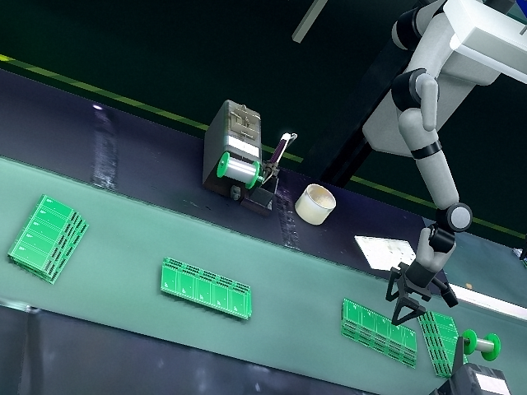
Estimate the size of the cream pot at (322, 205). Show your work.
Actual size ≈ 8.0 cm
Edges: (302, 194), (327, 214)
Size in the image = √((327 − 302)² + (214 − 194)²) = 32 px
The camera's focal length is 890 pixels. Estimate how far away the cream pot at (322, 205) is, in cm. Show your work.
Depth = focal length × actual size / size in the image = 890 × 8.0 / 32 = 222.5 cm
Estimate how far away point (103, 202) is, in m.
1.850
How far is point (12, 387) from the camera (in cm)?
141.1
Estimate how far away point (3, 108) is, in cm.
189.4
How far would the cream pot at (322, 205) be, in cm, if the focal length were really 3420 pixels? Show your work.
Depth = focal length × actual size / size in the image = 3420 × 8.0 / 32 = 855.0 cm
